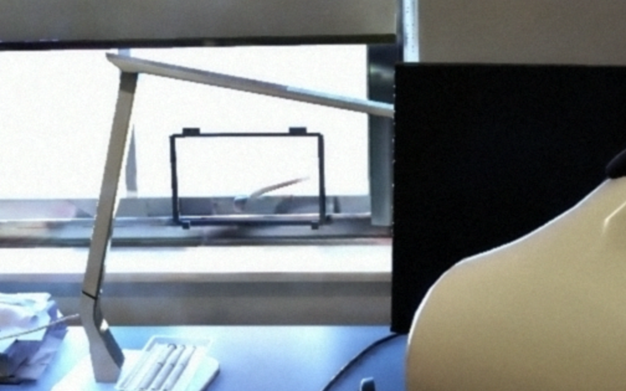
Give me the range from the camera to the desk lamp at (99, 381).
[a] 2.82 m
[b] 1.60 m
b
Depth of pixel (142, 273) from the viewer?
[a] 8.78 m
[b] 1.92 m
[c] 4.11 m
b
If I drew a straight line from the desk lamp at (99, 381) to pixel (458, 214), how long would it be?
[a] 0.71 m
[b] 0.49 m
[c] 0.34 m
b
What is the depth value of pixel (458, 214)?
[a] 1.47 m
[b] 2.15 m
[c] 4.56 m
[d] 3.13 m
a
